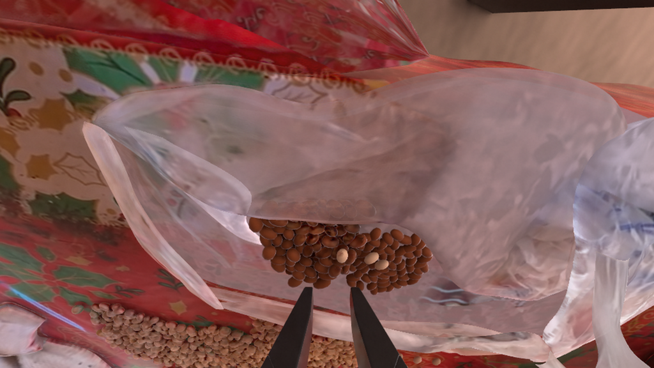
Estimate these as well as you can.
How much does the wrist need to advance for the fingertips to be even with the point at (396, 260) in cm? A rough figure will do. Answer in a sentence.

Along the tool axis, the point at (396, 260) sits beyond the tool tip by 3cm.

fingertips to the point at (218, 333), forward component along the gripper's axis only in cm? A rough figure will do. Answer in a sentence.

The axial distance from the jaws to the point at (218, 333) is 3cm.

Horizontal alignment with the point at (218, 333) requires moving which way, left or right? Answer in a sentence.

To line up with the point at (218, 333), the gripper must shift left.

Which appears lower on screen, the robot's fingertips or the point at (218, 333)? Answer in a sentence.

In the image, the point at (218, 333) appears lower than the robot's fingertips.

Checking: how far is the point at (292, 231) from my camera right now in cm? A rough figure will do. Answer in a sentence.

The range from the camera to the point at (292, 231) is 13cm.

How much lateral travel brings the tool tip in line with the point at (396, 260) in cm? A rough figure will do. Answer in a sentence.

The sideways correction needed to align the end effector with the point at (396, 260) is 4cm to the right.

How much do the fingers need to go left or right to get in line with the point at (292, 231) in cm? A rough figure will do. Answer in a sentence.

The left-right offset of the point at (292, 231) with respect to the end effector is 2cm to the left.

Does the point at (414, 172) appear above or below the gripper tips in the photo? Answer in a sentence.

The point at (414, 172) appears above the gripper tips in the photo.

